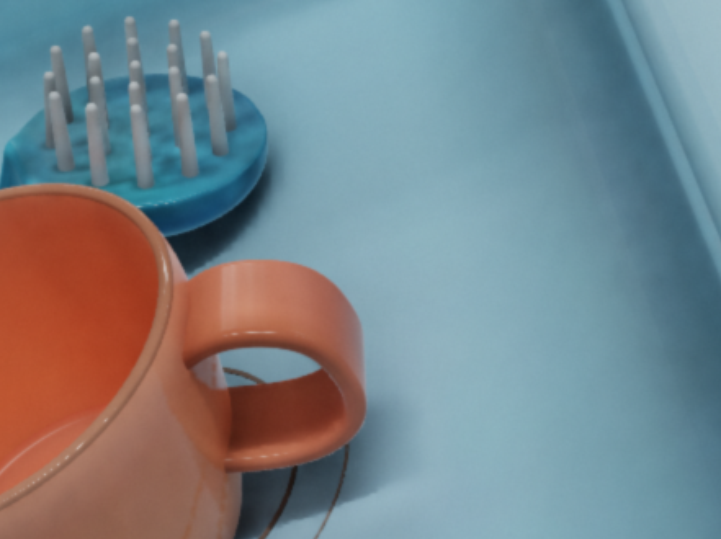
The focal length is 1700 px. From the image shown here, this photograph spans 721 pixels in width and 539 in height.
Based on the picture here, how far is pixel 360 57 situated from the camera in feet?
0.94

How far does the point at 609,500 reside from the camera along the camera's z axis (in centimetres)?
21.0

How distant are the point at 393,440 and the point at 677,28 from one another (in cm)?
8.0

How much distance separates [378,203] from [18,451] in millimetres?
65

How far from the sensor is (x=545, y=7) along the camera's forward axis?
0.910 feet

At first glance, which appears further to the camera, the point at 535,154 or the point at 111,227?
the point at 535,154

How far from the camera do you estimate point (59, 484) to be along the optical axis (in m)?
0.19

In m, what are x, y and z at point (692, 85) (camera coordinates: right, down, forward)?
(0.033, -0.018, 0.166)

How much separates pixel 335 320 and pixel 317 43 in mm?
95

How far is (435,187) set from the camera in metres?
0.26

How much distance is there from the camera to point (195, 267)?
0.884 feet

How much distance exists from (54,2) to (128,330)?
87 mm

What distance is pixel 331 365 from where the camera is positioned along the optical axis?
0.21m

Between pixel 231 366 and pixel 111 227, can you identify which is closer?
pixel 111 227

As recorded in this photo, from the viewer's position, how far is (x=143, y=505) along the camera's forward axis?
0.668 ft

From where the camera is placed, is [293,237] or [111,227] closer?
[111,227]

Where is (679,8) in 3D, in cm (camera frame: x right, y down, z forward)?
(3.3, -2.7, 17.5)
